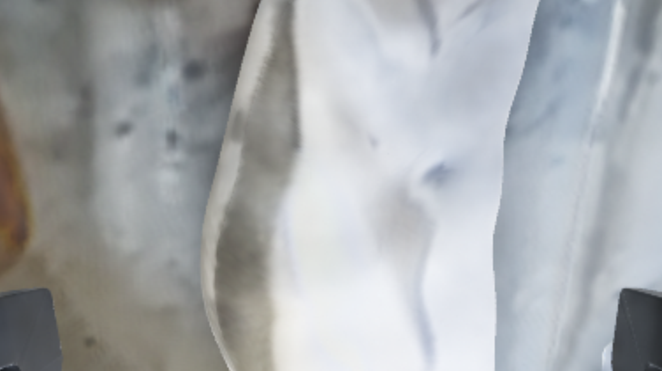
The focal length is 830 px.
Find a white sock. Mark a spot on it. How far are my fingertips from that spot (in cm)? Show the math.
Where the fingertips would meet: pixel (336, 325), depth ≈ 13.2 cm
White sock: pixel (368, 2), depth ≈ 13.6 cm
Forward = object depth − fingertip depth = 13.6 − 13.2 = 0.4 cm
Right of the fingertips ≈ 0.5 cm
Down from the fingertips ≈ -5.3 cm
Distance = √(forward² + right² + down²) = √(0.4² + 0.5² + (-5.3)²) = 5.3 cm
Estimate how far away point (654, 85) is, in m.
0.163
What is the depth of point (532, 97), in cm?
16.4
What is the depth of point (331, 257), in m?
0.149
